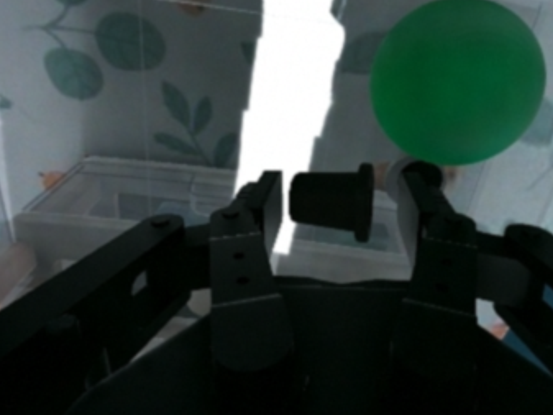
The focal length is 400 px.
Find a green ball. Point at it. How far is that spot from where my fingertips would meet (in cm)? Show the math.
Where the fingertips would meet: at (340, 199), depth ≈ 15.4 cm
Green ball: at (430, 74), depth ≈ 10.2 cm
Ahead = object depth − fingertip depth = 10.2 − 15.4 = -5.2 cm
Right of the fingertips ≈ 2.0 cm
Down from the fingertips ≈ -3.8 cm
Total distance = √(ahead² + right² + down²) = √((-5.2)² + 2.0² + (-3.8)²) = 6.7 cm
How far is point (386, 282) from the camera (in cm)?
8.8
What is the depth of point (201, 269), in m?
0.110
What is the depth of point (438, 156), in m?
0.114
